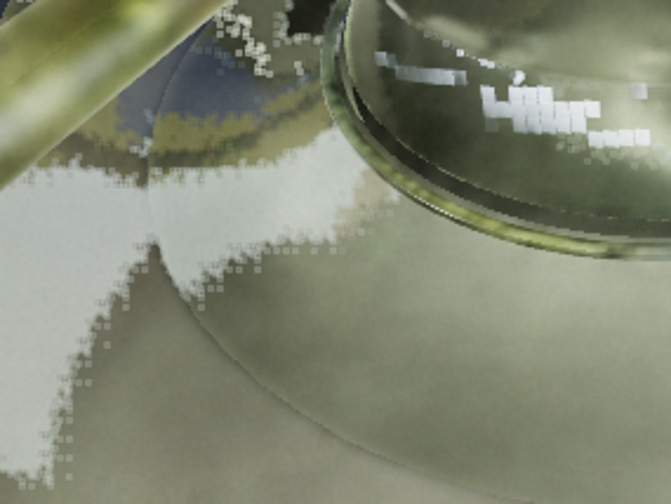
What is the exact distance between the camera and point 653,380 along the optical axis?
0.361 ft

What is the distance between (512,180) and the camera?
120 millimetres

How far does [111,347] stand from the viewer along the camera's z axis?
5.18 inches

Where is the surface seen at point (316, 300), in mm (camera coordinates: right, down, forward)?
(-2, 5, 128)

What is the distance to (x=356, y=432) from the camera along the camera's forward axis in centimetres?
11.6

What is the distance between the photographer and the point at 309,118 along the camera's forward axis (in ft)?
0.473

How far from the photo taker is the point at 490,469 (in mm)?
110

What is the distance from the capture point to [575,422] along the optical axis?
0.110m

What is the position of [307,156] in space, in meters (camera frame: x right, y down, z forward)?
(-0.003, -0.012, 0.141)

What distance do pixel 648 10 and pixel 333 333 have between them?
49mm

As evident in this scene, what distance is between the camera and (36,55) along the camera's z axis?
67 mm

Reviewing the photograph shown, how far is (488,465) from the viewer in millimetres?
110

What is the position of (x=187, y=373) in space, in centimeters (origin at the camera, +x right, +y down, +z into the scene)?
(-1.6, 1.3, 12.7)

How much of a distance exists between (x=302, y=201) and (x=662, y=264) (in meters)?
0.045
